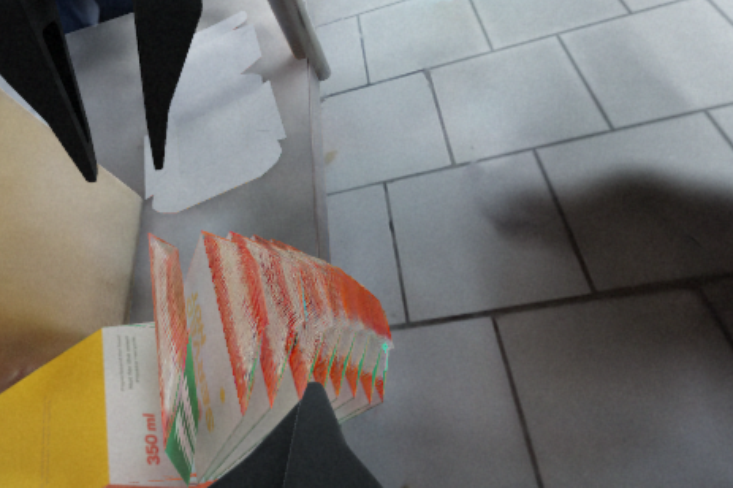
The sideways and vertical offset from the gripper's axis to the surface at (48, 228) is 23.6 cm left and 1.8 cm down.
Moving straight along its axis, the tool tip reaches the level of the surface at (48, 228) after 23.6 cm.
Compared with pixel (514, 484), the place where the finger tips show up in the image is higher.
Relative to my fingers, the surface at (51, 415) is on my left.
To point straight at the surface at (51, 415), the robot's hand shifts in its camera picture down.
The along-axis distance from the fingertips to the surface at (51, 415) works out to 12.1 cm.
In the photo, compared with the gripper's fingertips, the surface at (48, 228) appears higher.
